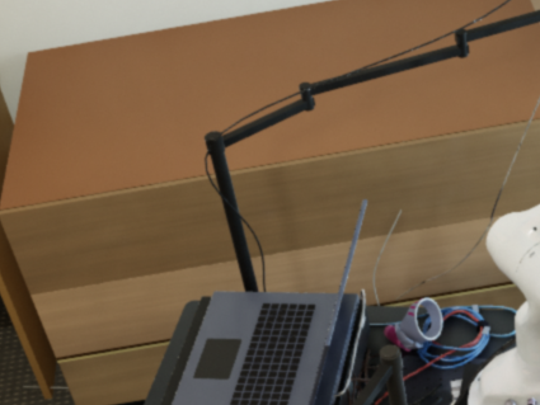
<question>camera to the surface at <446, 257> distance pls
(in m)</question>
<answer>3.27 m</answer>
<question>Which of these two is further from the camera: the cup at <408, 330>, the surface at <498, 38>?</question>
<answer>The surface at <498, 38></answer>
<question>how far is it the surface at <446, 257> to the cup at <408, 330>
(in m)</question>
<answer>0.72 m</answer>
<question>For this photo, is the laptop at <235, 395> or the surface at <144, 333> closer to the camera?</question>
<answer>The laptop at <235, 395></answer>
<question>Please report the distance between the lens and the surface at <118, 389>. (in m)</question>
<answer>3.49 m</answer>
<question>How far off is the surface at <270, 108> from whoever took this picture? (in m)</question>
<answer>3.27 m</answer>
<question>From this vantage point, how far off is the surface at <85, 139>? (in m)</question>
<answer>3.31 m</answer>
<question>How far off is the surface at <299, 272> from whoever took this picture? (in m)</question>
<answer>3.27 m</answer>
